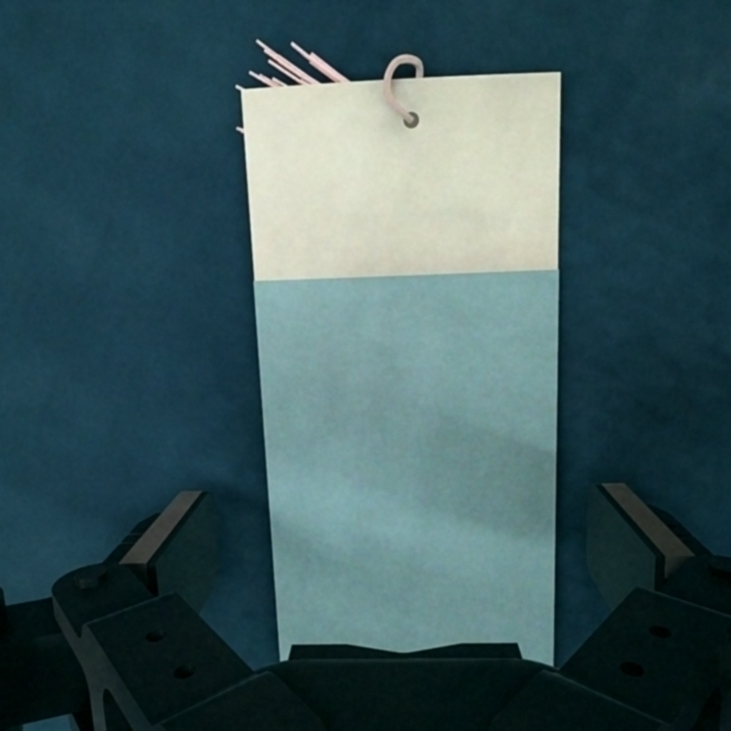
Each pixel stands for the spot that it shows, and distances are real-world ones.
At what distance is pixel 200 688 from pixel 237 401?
0.090 meters

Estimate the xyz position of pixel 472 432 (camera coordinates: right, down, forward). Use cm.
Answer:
(2.5, 1.6, 14.9)

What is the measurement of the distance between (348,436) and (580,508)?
5.9 cm

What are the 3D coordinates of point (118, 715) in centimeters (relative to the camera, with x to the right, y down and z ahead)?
(-3.2, 4.5, 8.3)

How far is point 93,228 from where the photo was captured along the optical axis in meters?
0.149

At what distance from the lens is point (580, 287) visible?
0.479 feet

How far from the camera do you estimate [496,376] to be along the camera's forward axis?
0.482ft

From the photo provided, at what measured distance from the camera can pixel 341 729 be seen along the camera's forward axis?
0.233 ft

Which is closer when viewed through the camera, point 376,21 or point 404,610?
point 376,21

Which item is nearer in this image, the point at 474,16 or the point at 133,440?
the point at 474,16

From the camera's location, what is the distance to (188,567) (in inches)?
5.06

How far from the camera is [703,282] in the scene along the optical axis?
0.144 meters

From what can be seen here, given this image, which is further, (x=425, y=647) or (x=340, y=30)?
(x=425, y=647)

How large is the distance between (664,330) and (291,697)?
0.393 feet

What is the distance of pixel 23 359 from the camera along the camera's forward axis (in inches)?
6.11

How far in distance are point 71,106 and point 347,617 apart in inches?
5.40

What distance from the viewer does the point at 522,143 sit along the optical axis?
13.8 centimetres

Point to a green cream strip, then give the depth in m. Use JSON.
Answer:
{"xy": [413, 372], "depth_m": 0.147}
